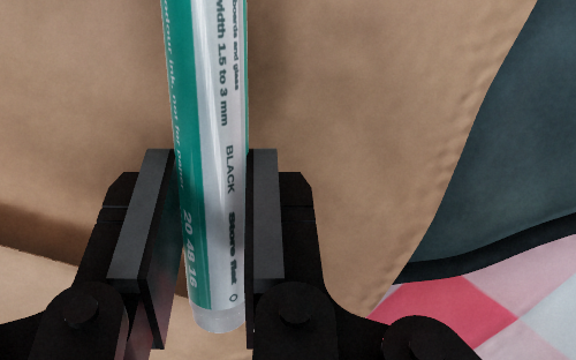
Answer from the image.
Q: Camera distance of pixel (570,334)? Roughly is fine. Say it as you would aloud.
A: Eighteen centimetres.
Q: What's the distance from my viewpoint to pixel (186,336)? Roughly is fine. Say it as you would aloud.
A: Fifteen centimetres.
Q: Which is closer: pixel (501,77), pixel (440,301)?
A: Pixel (501,77).
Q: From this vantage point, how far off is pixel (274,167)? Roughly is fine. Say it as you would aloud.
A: Ten centimetres.
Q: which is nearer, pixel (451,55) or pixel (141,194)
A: Pixel (141,194).
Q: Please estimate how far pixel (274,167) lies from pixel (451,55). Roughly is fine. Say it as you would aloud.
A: Five centimetres.
